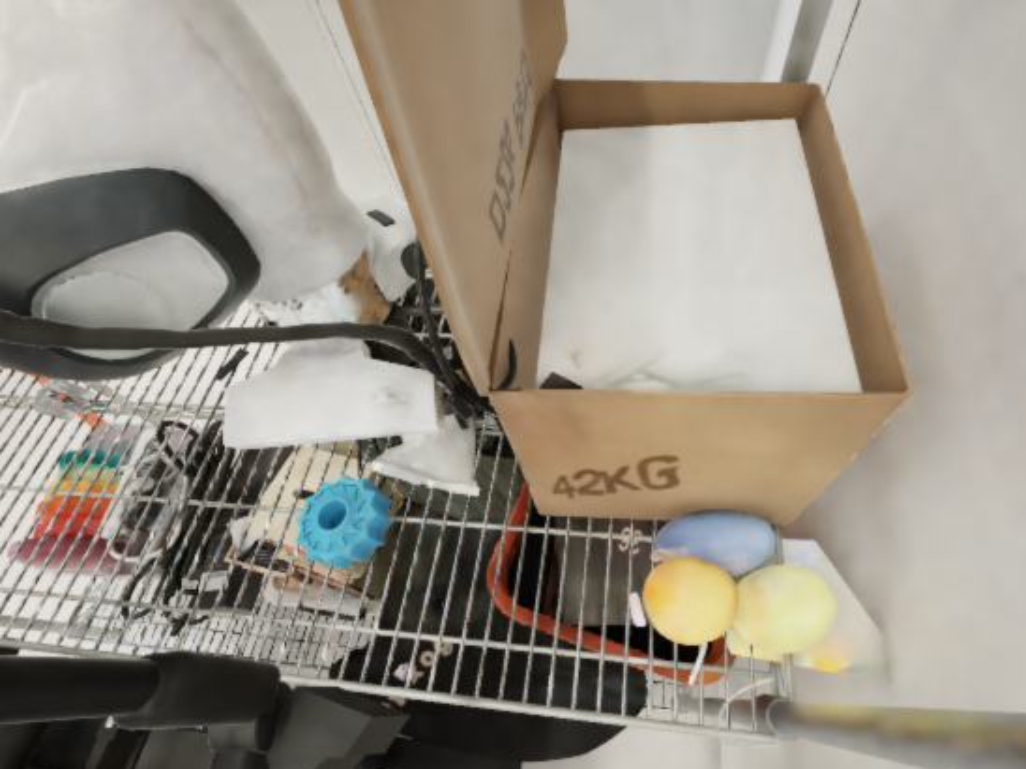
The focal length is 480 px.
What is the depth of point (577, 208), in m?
0.372
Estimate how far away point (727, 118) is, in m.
0.418
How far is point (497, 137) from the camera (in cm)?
29.7
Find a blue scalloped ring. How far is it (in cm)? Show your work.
Position in the image: (360, 511)
Opposite edges: (328, 564), (359, 479)
Size in the image = √((359 − 328)² + (564 − 479)²) = 90 px
Physical size ≈ 8.0 cm
Depth = focal length × physical size ÷ size in the image = 480 × 8.0 ÷ 90 = 42.7 cm
